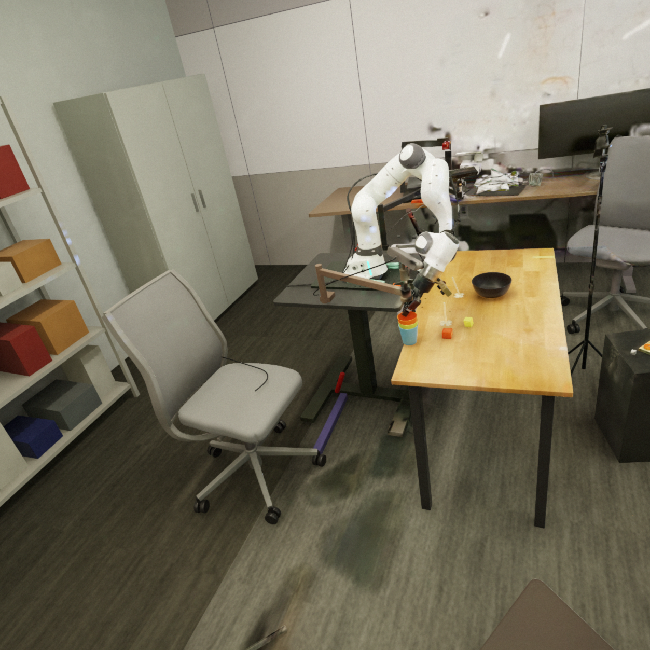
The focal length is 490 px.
Question: Need the closer of the point at 516,392 and the black bowl at 501,282 to the camera.
Answer: The point at 516,392

Question: Need the closer of the point at 204,376 and the point at 634,607 to the camera.
Answer: The point at 634,607

Question: Quick one: depth of the point at 143,370?
Answer: 204 cm

Question: Please tell me the depth of the point at 624,369 as seen from the camera.
Answer: 204 cm

